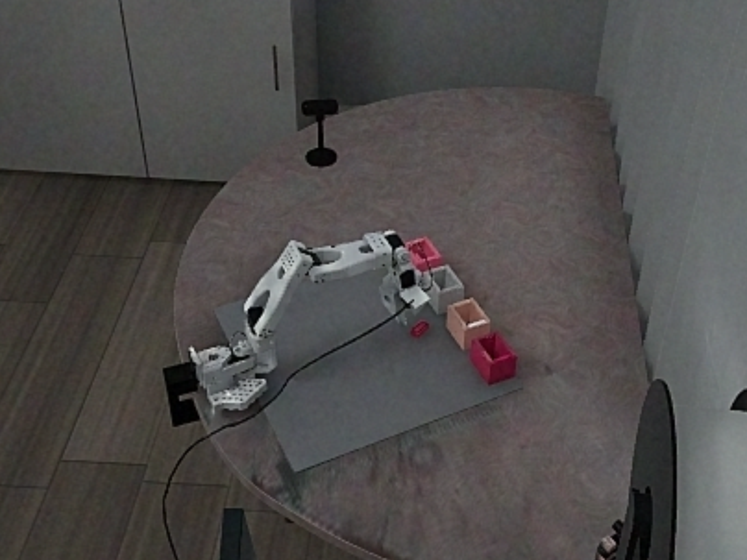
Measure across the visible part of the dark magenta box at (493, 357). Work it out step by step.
Physical span ≈ 7.7 cm
Edges: (486, 334), (501, 380)
Span in pixels = √((501 − 486)² + (380 − 334)²) = 48 px
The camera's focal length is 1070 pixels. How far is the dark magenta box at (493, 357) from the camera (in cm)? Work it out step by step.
Depth = focal length × physical span ÷ span in pixels = 1070 × 7.7 ÷ 48 = 171.6 cm
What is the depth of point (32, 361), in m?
2.694
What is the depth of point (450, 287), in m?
1.798
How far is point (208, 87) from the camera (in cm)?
305.3
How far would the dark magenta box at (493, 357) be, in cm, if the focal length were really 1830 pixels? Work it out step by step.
Depth = focal length × physical span ÷ span in pixels = 1830 × 7.7 ÷ 48 = 293.6 cm
